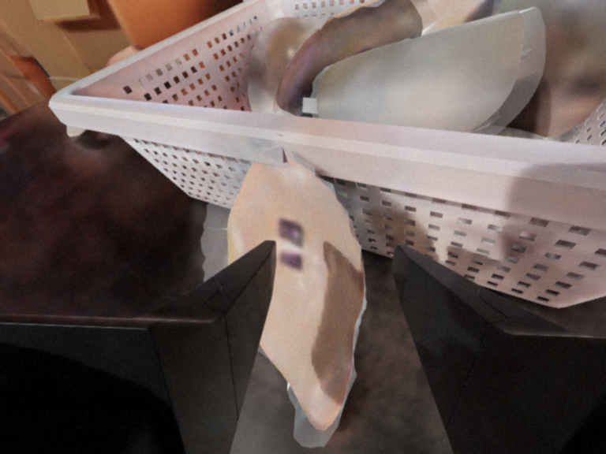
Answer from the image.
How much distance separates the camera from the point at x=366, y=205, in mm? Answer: That's 157 millimetres.
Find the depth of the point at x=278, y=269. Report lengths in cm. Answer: It's roughly 16.6 centimetres from the lens.
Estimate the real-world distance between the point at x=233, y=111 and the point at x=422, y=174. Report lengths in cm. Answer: That's roughly 9.0 centimetres.
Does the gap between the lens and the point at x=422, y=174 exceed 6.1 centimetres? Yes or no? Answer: Yes
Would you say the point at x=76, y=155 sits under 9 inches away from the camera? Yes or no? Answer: No
